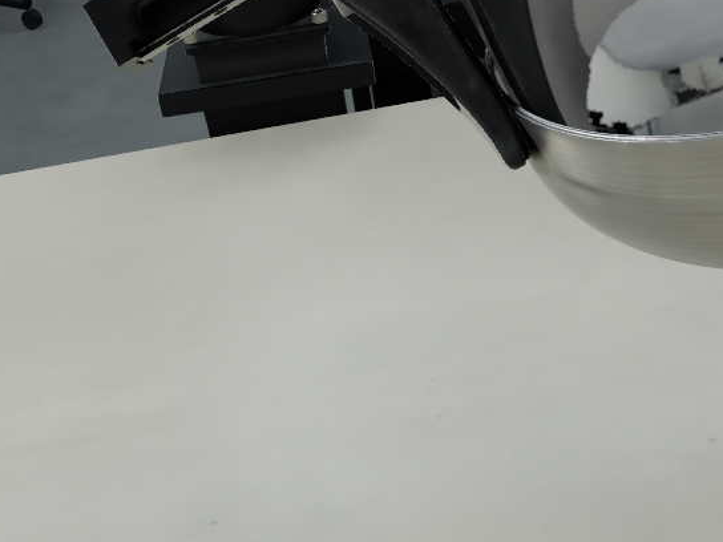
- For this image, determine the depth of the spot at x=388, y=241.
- about 53.0cm
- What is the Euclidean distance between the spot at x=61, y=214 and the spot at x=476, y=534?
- about 31.4cm
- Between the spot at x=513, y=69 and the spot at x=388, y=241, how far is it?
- about 24.9cm
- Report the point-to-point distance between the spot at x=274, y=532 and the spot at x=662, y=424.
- about 13.6cm
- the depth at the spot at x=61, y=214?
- about 59.7cm
